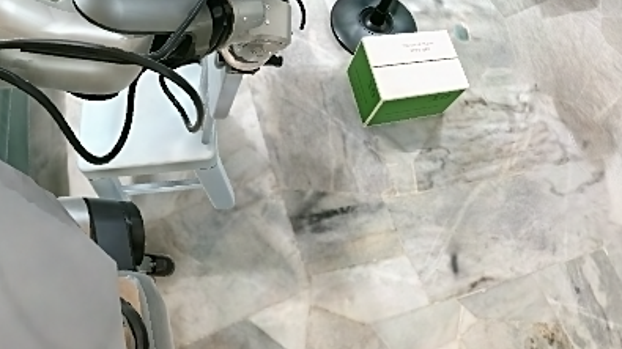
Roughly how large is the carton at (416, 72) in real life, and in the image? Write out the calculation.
True size ≈ 33.6 cm
Edge pixels: (349, 84), (461, 65)
Apparent size = sqrt((461 - 349)^2 + (84 - 65)^2) = 114 px
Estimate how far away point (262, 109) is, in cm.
126.7
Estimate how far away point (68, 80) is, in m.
0.226
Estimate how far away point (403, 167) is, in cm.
130.7
